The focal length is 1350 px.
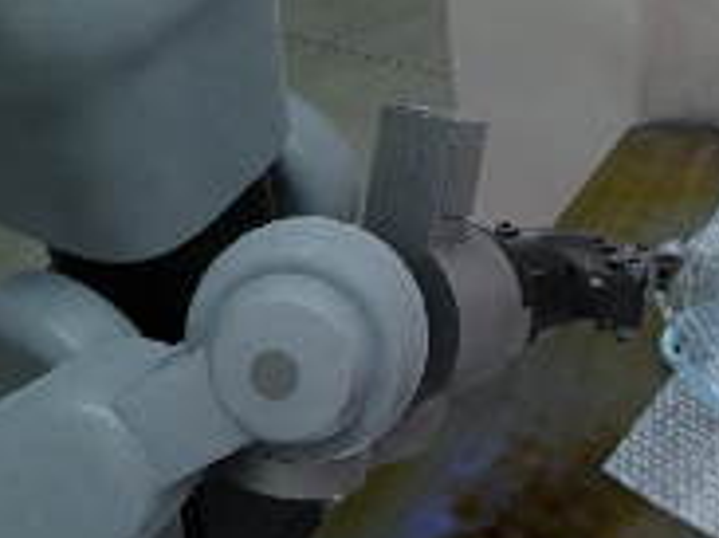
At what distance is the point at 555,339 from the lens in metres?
1.017

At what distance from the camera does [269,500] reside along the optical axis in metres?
1.062

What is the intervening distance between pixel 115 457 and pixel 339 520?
1.412ft

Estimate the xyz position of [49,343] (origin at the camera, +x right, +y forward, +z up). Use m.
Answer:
(-0.180, 0.786, -0.043)

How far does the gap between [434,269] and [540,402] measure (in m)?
0.441

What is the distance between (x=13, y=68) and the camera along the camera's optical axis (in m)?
0.665

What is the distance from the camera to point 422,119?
558mm

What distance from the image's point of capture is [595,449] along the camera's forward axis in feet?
3.068

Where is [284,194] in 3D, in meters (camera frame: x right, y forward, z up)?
(-0.051, 0.928, 0.051)

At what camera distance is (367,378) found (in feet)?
1.628

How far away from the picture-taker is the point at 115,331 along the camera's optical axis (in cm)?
79.9

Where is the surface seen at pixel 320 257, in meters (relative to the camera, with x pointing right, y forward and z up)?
(-0.014, 0.500, 0.004)

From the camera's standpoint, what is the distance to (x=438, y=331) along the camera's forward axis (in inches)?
21.95

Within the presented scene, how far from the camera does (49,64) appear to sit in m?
0.664
